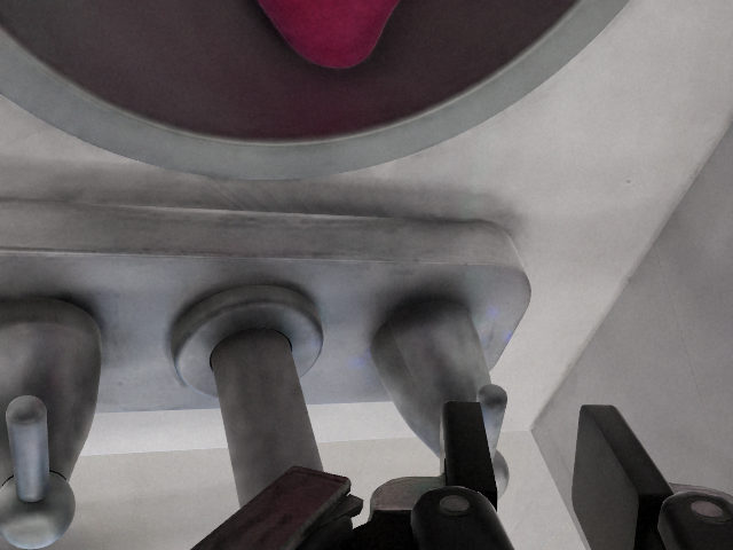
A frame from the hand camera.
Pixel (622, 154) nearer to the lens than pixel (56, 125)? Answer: no
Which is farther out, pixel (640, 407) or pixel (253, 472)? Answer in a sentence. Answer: I think pixel (640, 407).
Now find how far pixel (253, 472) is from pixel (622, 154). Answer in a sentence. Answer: I get 127 mm.
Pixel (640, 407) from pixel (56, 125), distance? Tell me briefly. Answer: About 186 mm.
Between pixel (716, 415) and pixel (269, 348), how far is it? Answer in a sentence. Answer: That's roughly 124 mm.
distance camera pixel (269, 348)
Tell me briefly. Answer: Looks like 208 mm.
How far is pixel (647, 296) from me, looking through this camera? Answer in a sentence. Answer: It's 265 mm away.
